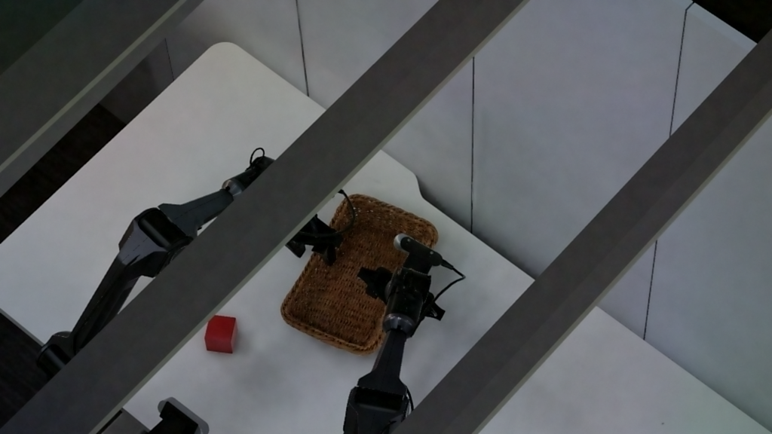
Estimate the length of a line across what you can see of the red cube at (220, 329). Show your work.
Real span ≈ 6.7 cm
Edge pixels: (218, 351), (223, 315)
Span in the image = sqrt((223 - 218)^2 + (351 - 315)^2) = 36 px
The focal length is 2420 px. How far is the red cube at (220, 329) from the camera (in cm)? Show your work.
Distance = focal length * real span / span in the image = 2420 * 6.7 / 36 = 450.4 cm
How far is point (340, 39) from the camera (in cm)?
430.7
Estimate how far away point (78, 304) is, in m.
4.385
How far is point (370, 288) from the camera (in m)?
4.200
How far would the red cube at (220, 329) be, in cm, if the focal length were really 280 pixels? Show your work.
Distance = focal length * real span / span in the image = 280 * 6.7 / 36 = 52.1 cm
